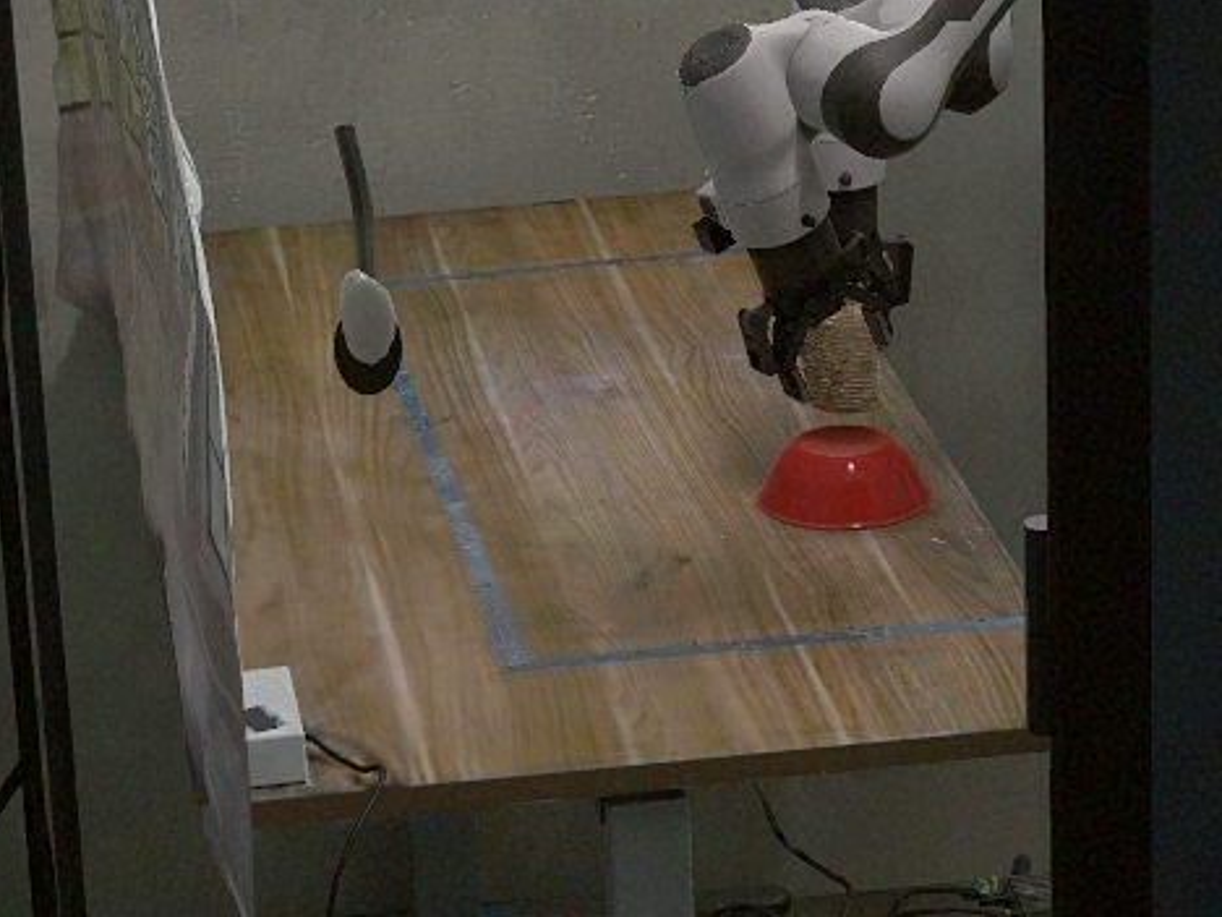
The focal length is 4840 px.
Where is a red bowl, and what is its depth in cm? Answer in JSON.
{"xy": [849, 466], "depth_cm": 437.7}
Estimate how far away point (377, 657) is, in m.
4.16
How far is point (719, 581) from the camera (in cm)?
427.5
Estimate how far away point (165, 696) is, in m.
5.46
